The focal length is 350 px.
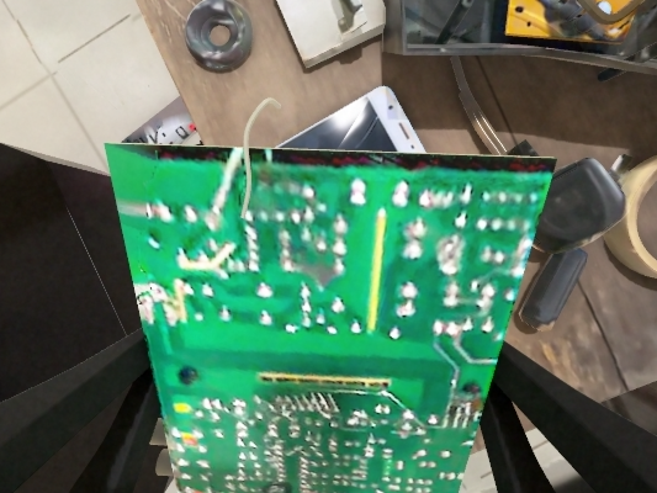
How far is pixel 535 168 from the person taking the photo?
0.07 metres

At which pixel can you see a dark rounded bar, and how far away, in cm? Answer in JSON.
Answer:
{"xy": [541, 309], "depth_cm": 22.9}

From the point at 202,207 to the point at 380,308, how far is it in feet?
0.16

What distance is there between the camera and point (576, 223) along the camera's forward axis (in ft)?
0.73

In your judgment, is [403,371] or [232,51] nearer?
[403,371]

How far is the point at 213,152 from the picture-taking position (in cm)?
7.2

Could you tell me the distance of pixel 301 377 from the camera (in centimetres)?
9.6

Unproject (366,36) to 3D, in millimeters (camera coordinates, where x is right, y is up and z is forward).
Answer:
(25, 142, 238)

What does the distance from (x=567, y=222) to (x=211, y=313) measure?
0.746 ft

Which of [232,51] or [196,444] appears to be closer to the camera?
[196,444]

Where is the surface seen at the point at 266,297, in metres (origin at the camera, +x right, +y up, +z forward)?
(-0.015, -0.013, 0.086)

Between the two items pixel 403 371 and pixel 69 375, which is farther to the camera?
pixel 403 371

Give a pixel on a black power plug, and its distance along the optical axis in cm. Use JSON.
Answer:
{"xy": [581, 200], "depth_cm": 22.2}

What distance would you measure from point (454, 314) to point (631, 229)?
0.21 metres

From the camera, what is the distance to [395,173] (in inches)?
2.90

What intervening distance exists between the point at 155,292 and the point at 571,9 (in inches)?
10.15

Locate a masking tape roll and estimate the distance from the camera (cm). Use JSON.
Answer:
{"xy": [630, 252], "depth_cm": 23.1}

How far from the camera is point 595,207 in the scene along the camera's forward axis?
0.22 meters

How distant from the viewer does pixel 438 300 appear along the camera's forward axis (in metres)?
0.09

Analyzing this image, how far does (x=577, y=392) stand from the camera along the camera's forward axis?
0.07 m

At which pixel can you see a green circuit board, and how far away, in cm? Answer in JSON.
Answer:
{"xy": [273, 313], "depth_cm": 8.8}
